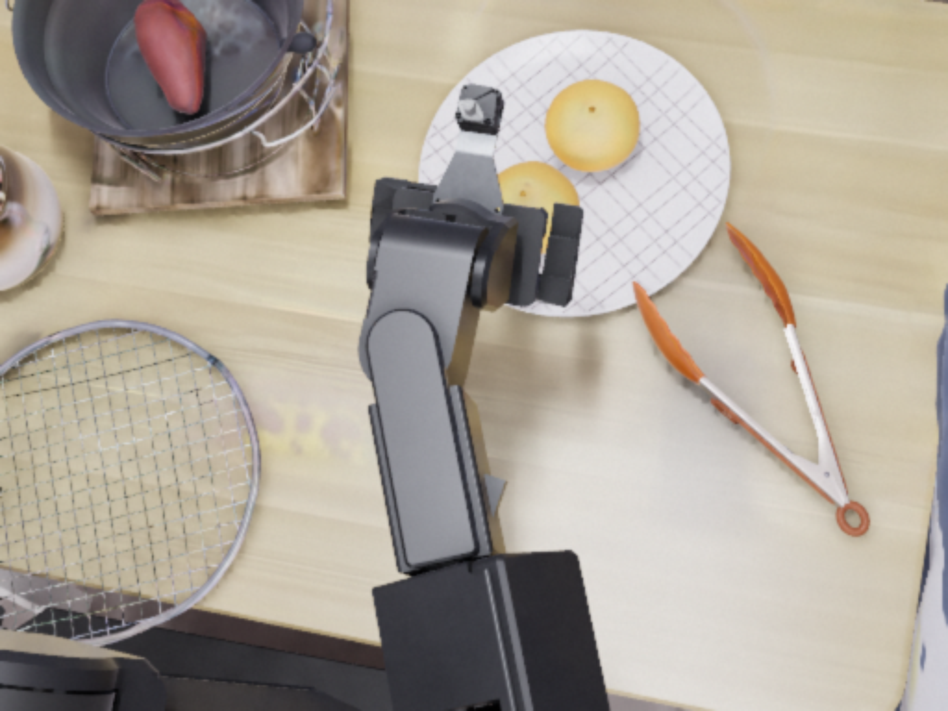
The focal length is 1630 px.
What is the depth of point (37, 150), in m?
1.403
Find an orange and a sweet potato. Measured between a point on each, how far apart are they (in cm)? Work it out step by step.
Orange: at (597, 137), depth ≈ 127.2 cm
Sweet potato: at (171, 52), depth ≈ 128.1 cm
Difference in the image plane ≈ 34.2 cm
Depth difference = 128.1 − 127.2 = 0.9 cm
Total distance = √(difference in the image plane² + depth difference²) = √(34.2² + 0.9²) = 34.2 cm
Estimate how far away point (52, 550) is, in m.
1.277
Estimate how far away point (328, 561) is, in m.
1.249
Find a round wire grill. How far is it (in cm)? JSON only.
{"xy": [178, 610], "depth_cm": 124.2}
